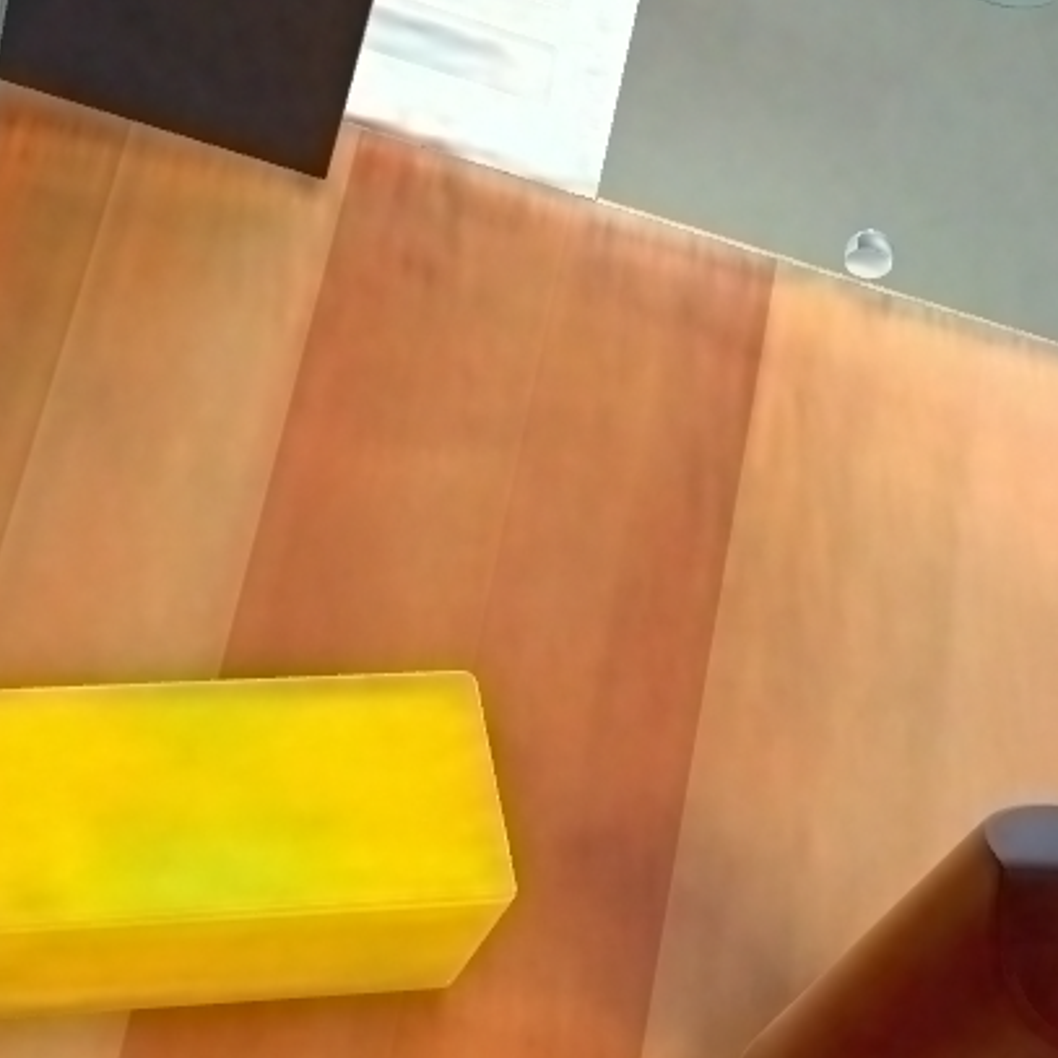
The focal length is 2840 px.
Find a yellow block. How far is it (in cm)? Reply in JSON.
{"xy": [289, 812], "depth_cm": 30.6}
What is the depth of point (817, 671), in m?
0.362
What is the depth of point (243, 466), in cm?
35.8
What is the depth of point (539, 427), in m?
0.369
